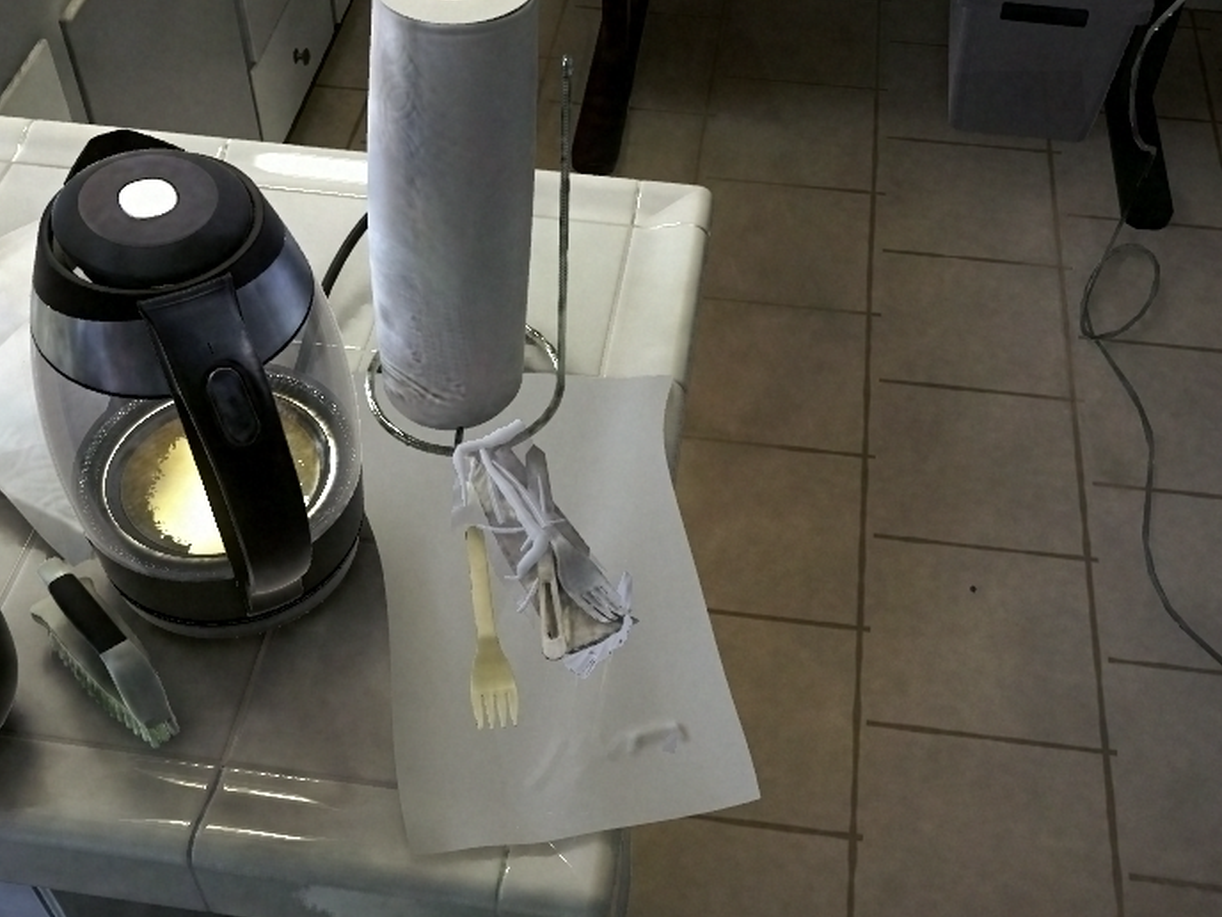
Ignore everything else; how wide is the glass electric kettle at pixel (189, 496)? 15.0cm.
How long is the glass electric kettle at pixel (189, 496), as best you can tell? 25.6cm.
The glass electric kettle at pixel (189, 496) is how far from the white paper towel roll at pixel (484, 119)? 24.0cm.
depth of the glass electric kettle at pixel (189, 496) 72.6cm.
